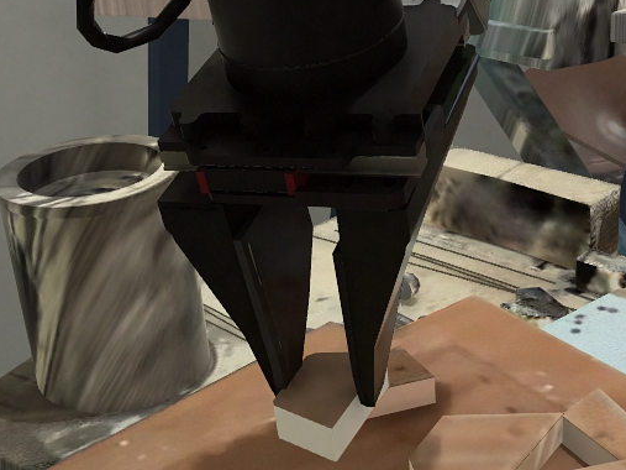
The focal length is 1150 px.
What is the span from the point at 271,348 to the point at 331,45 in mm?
101

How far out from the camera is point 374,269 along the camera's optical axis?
1.096 feet

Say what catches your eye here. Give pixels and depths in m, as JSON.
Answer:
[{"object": "wooden offcut", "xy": [453, 464], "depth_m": 0.418}]

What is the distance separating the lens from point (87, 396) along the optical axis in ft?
2.17

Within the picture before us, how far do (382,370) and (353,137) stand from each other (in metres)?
0.09

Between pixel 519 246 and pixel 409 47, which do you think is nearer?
pixel 409 47

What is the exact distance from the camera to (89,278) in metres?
0.63

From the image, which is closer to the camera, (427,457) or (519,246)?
(427,457)

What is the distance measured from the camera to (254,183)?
331mm

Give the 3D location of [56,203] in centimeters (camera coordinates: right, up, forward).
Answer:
(-13.7, 1.7, 61.5)

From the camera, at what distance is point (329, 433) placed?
0.36m

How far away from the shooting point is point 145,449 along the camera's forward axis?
1.519 feet

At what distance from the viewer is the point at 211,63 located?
366 millimetres

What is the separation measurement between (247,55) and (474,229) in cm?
52.4

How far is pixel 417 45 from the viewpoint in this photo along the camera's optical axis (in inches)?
13.79

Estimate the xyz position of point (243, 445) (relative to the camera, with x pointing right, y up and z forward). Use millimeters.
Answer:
(-28, -84, 460)

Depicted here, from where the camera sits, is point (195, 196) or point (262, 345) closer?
point (195, 196)

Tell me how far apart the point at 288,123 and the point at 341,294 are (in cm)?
5.4
